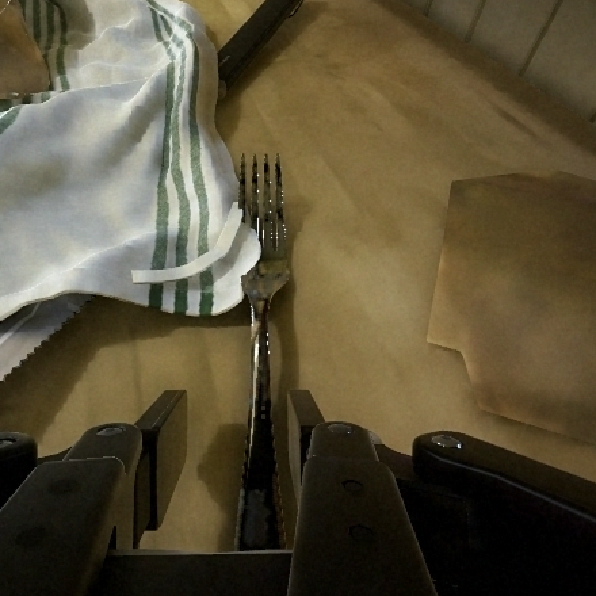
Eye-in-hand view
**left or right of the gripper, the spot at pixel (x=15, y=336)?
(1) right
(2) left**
(2)

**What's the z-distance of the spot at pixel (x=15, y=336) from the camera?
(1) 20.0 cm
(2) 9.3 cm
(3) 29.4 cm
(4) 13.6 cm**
(4)

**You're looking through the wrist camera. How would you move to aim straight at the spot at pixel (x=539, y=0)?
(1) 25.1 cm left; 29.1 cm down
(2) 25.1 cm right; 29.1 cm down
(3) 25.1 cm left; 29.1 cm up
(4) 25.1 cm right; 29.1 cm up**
(4)

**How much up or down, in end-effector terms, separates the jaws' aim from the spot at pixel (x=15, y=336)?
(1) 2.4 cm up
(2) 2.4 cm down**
(1)

